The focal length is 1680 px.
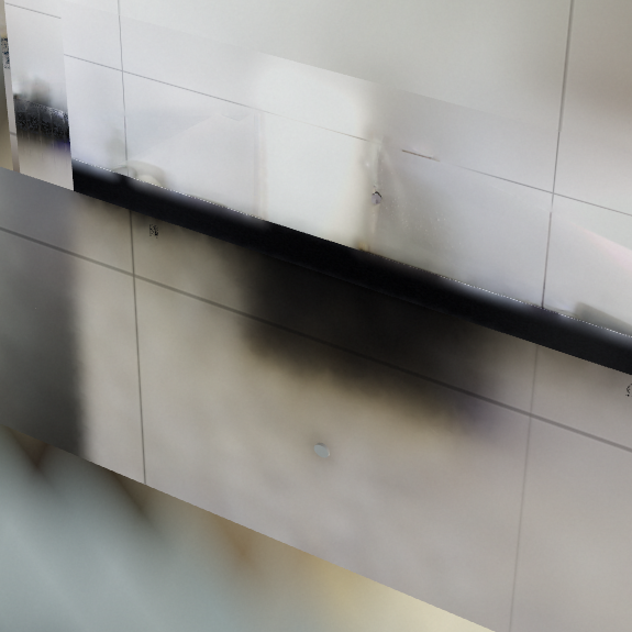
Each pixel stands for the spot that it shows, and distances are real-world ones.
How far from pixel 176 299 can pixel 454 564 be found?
3.191ft

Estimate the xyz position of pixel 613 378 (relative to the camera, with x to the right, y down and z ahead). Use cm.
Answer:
(65.0, 13.7, 367.3)

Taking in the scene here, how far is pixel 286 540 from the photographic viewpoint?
4.50 metres

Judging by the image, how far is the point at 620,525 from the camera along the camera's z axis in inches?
151.51

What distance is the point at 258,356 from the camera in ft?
13.92

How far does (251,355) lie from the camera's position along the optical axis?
13.962ft

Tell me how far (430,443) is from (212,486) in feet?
2.52

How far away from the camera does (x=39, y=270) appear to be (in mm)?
4555

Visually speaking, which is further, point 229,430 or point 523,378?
point 229,430

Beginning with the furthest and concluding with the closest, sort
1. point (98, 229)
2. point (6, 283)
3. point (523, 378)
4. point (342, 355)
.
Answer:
point (6, 283), point (98, 229), point (342, 355), point (523, 378)

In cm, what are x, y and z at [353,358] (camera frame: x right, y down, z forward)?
(9.0, 10.4, 406.9)

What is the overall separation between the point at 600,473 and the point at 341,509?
2.592 feet

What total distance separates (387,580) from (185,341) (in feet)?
2.67

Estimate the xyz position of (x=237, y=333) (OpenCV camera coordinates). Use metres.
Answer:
(-0.197, 0.044, 4.246)

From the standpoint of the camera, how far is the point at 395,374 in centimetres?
401.7

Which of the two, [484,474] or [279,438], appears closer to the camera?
[484,474]

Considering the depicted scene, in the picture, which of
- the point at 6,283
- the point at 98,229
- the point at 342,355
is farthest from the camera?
the point at 6,283

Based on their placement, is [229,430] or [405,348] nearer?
[405,348]

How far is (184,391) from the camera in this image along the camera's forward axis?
4.46 metres

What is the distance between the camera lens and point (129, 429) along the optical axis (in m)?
4.65

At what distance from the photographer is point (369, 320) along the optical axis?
3.98m

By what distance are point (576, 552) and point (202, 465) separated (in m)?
1.10

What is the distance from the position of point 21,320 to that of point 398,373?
1231 millimetres
